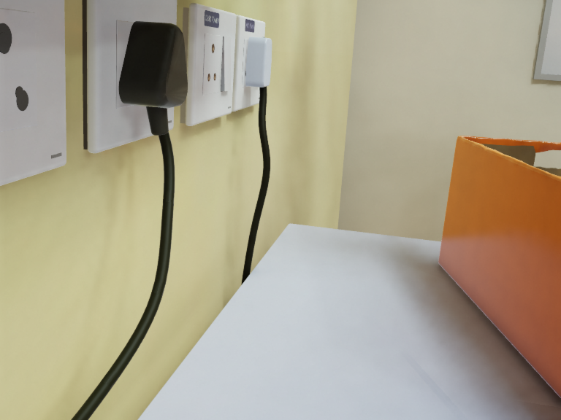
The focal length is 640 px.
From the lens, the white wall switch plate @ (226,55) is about 53 cm away.
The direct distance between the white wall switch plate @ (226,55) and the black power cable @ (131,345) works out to 29 cm.
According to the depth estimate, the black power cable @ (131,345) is 32 cm from the camera.
